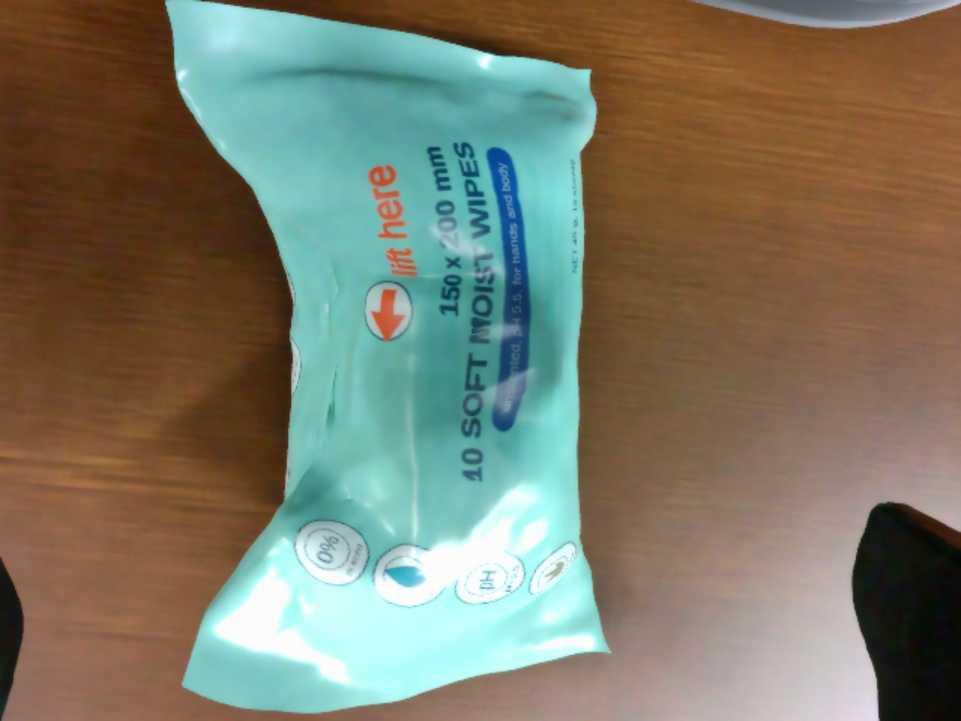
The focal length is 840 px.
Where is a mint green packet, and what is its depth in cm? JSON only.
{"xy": [455, 226], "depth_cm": 13.6}
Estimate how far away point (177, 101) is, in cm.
17.8
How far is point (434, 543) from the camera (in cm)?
14.2
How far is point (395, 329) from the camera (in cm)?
14.3
